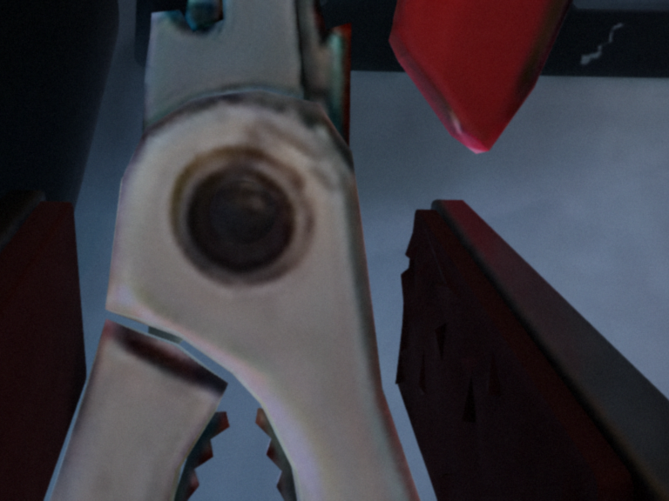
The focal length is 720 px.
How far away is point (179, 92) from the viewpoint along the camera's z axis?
0.083 metres

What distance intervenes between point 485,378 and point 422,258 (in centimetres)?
2.0

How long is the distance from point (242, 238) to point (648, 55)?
0.742ft

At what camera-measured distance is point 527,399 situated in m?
0.046

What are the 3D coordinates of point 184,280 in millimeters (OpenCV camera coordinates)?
(-16, 3, 75)

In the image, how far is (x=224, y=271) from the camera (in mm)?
76

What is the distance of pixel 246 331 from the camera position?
0.246 ft

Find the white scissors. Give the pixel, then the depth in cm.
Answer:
[283, 198], 7.8 cm

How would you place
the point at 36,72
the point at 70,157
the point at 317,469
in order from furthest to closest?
the point at 70,157 → the point at 36,72 → the point at 317,469

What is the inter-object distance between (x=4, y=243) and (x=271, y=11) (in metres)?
0.044

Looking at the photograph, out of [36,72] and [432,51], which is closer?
[432,51]

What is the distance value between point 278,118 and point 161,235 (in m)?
0.018

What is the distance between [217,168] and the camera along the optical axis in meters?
0.077

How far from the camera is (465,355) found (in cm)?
5.7

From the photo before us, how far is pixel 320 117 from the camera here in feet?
0.265

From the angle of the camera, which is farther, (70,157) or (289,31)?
(70,157)

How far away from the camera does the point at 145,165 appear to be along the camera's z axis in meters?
0.077

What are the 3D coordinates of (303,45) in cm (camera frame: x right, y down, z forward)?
(-0.4, -2.5, 8.9)
